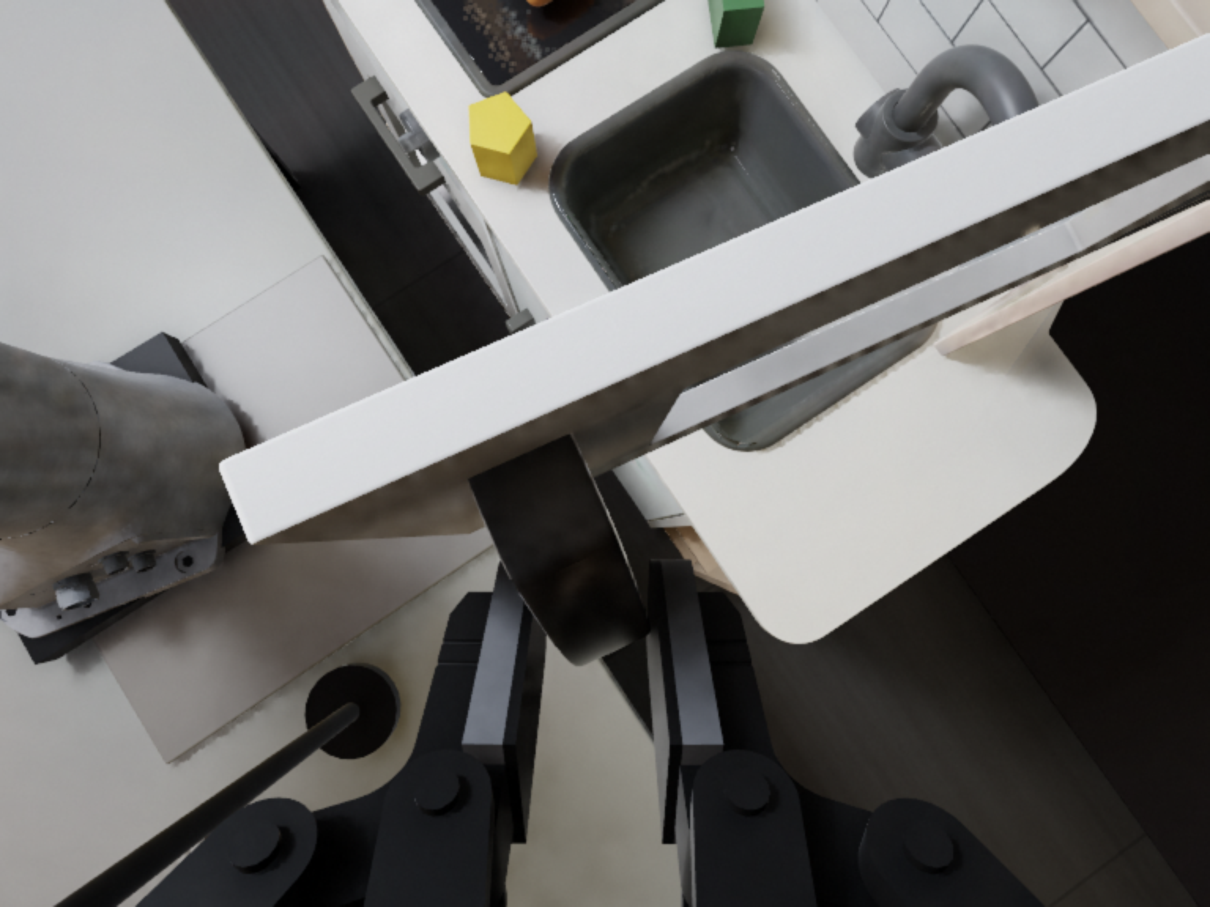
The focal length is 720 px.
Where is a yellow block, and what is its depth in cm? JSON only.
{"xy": [495, 153], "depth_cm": 44.2}
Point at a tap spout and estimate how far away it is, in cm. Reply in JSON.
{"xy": [938, 79], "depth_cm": 38.2}
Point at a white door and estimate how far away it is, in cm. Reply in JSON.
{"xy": [1092, 145], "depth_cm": 7.0}
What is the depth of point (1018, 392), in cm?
46.7
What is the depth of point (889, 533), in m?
0.46
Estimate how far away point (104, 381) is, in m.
0.45
